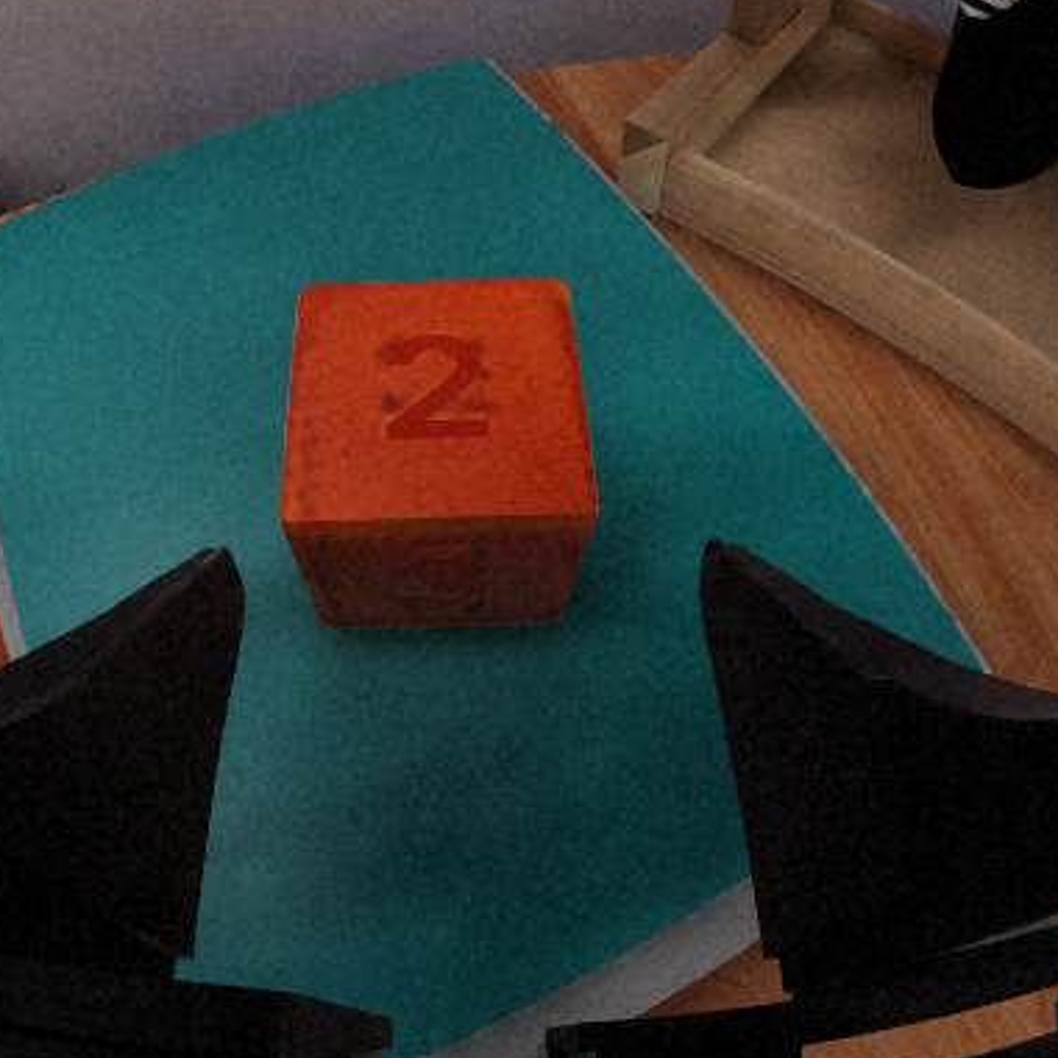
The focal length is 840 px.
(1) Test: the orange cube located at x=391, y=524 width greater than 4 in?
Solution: no
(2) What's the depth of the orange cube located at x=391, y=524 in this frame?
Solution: 0.157 m
